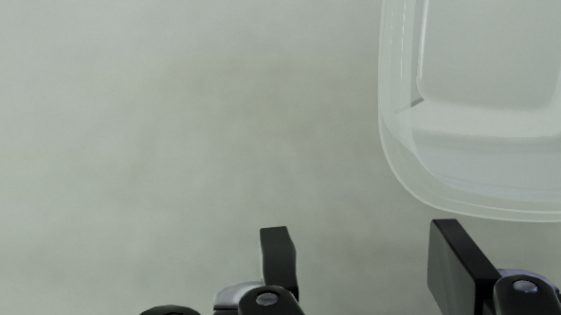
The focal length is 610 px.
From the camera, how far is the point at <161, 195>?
Estimated at 0.268 metres.

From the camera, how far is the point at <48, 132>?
Estimated at 0.249 metres.

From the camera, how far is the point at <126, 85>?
Estimated at 0.255 metres.

